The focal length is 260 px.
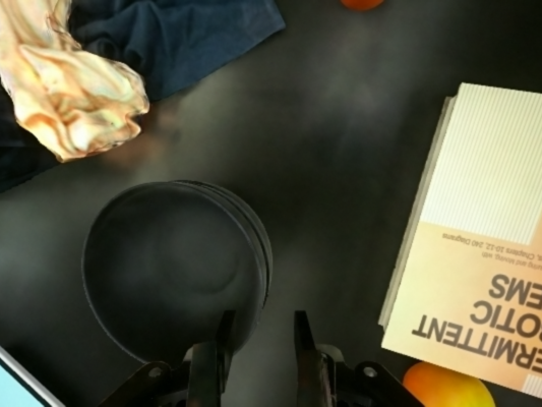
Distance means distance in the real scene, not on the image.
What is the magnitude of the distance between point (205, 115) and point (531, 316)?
1.211 ft

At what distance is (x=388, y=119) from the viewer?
26.2 cm

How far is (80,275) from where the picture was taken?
0.369 metres

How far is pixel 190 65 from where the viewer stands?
11.41 inches

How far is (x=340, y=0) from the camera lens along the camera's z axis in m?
0.257

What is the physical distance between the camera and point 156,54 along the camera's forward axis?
0.288m

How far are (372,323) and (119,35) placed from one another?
16.78 inches

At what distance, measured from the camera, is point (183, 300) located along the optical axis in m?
0.287

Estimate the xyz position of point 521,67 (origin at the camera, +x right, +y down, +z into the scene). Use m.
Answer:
(0.229, -0.124, 0.234)

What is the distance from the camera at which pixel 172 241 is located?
0.287 meters

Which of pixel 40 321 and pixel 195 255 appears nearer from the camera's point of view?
pixel 195 255

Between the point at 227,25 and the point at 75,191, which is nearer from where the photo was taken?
the point at 227,25

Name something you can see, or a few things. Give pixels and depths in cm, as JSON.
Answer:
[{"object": "black bowls", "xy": [253, 216], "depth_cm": 24.3}, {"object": "peach cloth", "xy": [27, 56], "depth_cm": 24.3}]

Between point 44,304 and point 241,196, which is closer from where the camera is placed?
point 241,196

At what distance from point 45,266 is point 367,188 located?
463mm

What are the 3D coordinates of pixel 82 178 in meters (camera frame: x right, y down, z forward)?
(-0.254, -0.033, 0.347)

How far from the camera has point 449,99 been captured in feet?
0.806

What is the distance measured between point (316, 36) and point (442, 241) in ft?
0.771
